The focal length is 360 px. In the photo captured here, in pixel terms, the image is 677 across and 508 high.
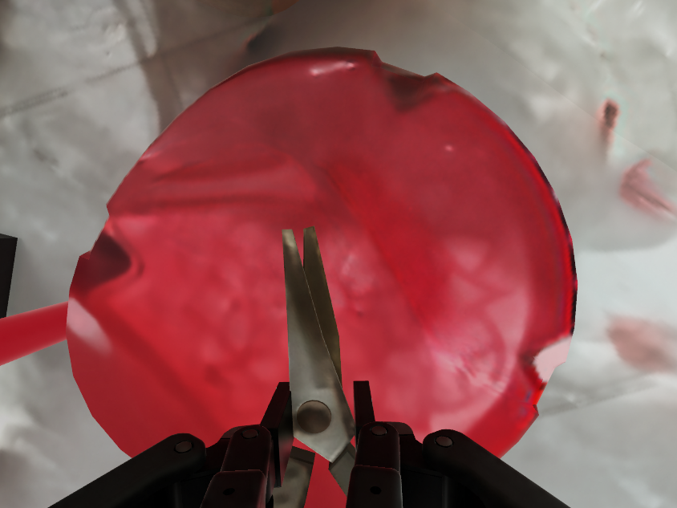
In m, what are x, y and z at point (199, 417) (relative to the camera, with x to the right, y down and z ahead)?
(-0.100, 0.119, 0.256)

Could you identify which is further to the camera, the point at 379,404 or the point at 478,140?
the point at 379,404

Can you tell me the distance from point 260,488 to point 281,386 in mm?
67

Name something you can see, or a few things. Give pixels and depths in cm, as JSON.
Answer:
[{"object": "scissors", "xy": [320, 360], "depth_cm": 14.0}]

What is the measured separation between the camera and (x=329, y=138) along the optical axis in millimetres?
239

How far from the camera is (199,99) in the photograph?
0.781ft

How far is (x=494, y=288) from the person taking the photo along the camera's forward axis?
9.50 inches

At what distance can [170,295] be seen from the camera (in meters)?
0.251

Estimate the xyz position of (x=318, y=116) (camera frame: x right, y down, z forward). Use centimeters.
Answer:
(-1.3, -8.9, 23.7)

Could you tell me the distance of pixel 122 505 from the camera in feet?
0.270

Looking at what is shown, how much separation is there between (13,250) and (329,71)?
1.385 ft

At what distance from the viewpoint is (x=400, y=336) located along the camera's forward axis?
249 millimetres

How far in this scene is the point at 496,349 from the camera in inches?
9.61

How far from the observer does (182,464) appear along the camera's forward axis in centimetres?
9.4

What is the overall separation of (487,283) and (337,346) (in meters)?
0.144
